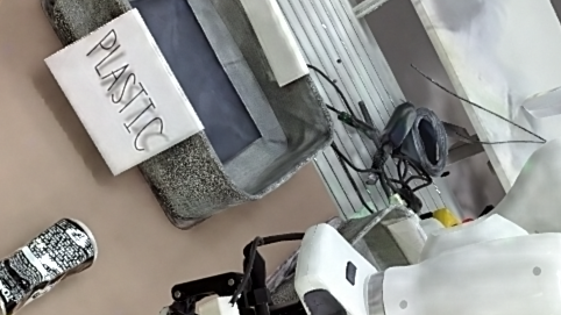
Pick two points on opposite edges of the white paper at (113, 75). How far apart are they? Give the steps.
Physical span ≈ 12.6 cm
Endpoints: (90, 33), (158, 153)
Span in the image = √((158 - 90)² + (153 - 33)²) = 138 px
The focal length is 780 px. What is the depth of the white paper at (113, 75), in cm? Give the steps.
Distance from the camera = focal length × physical span / span in the image = 780 × 12.6 / 138 = 71.2 cm
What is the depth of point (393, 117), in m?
1.43
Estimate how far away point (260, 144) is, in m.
0.94
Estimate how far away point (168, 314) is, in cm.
62.2
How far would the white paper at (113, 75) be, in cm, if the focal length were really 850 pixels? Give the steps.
Distance from the camera = focal length × physical span / span in the image = 850 × 12.6 / 138 = 77.6 cm
